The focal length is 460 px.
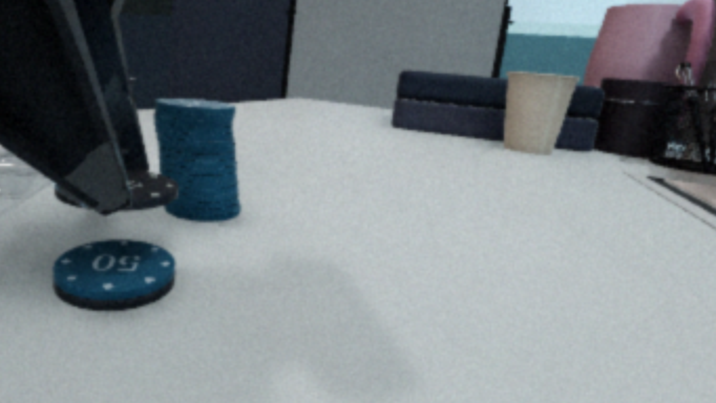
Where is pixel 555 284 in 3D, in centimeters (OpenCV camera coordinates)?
(7.3, 3.1, 21.1)

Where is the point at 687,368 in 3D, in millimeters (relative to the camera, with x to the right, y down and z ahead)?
(91, 46, 166)

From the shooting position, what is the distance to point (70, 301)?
0.122 metres

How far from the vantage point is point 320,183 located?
1.018 feet

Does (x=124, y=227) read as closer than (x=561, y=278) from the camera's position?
Yes

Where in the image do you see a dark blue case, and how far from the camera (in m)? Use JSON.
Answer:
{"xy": [492, 122], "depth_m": 0.677}

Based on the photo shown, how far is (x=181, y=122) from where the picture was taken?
0.189m

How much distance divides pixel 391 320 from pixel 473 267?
6.8 centimetres

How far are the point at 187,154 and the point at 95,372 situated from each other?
0.113 meters

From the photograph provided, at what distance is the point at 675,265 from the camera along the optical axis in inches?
10.32

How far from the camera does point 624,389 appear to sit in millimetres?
147

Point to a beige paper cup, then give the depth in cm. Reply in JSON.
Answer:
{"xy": [534, 118], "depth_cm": 58.4}

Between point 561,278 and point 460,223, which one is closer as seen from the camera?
point 561,278

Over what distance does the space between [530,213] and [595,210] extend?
5.9 centimetres

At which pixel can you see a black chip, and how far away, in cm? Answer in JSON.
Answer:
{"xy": [164, 189], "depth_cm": 13.6}

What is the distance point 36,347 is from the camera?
0.344ft

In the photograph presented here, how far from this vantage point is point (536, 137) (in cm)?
59.1

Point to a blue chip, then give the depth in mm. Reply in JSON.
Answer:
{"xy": [129, 273], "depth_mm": 135}

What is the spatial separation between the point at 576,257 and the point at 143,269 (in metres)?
0.200

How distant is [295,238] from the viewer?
0.681 feet

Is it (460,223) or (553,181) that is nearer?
(460,223)
